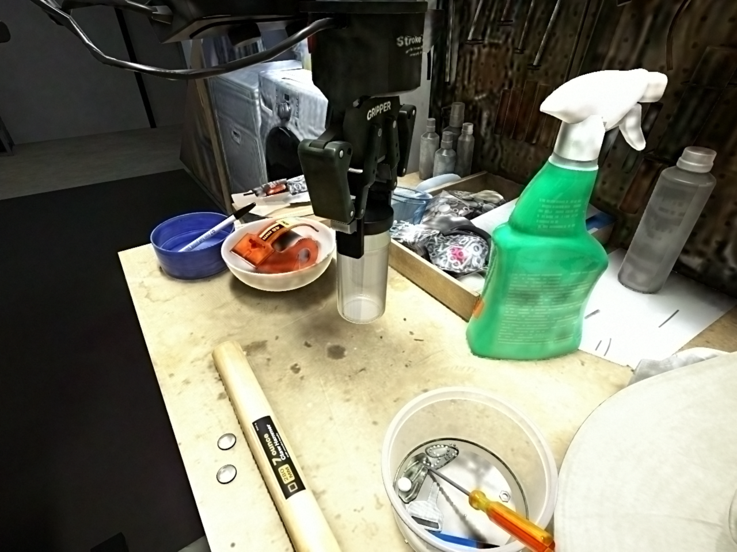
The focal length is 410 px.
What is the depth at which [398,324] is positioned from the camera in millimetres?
469

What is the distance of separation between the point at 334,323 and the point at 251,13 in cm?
31.3

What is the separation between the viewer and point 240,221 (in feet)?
2.19

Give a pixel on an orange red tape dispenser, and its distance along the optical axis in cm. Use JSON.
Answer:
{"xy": [267, 248], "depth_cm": 48.9}

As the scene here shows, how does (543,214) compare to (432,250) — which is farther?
(432,250)

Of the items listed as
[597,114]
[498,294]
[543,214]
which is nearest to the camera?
[597,114]

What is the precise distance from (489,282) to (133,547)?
4.186 ft

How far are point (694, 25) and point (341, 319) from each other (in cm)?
50.9

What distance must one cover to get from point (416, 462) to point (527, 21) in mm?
613

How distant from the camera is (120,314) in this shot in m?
1.94

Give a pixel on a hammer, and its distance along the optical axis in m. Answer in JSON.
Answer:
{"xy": [269, 441], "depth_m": 0.327}

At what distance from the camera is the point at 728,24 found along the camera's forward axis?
428 millimetres

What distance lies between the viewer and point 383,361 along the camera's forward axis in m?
0.42

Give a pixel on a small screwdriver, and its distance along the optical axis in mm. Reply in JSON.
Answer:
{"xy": [512, 522], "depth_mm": 229}

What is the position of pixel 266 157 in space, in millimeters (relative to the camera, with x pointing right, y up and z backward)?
(-406, 472, -1627)

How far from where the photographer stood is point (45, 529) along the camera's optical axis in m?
1.15

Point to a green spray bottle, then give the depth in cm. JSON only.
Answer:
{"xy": [563, 267], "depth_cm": 35.8}

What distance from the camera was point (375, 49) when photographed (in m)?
0.24

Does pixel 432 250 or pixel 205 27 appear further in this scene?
pixel 432 250

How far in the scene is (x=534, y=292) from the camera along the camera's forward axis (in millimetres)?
372

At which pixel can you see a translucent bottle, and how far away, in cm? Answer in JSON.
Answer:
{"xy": [669, 202], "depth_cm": 44.5}

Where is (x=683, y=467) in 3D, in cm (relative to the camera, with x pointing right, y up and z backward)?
(20.8, -12.7, -27.0)
